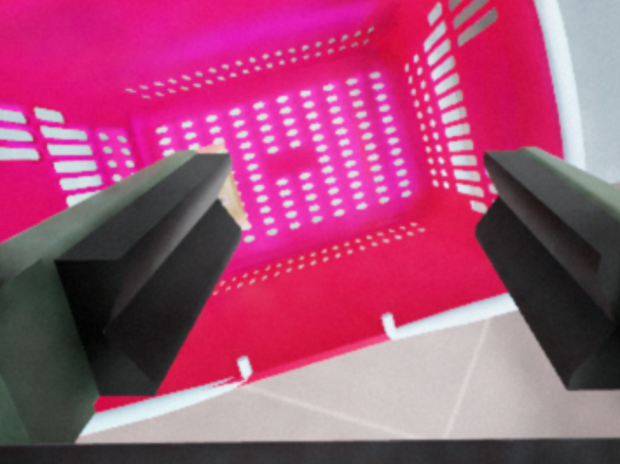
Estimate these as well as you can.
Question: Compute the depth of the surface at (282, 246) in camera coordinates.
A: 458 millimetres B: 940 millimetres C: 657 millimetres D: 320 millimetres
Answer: A

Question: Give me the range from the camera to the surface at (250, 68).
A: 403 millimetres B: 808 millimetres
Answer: A

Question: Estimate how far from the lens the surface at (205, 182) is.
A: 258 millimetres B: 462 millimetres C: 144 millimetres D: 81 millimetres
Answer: D

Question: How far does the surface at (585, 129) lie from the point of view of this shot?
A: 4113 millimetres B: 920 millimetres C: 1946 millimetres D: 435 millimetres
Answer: D

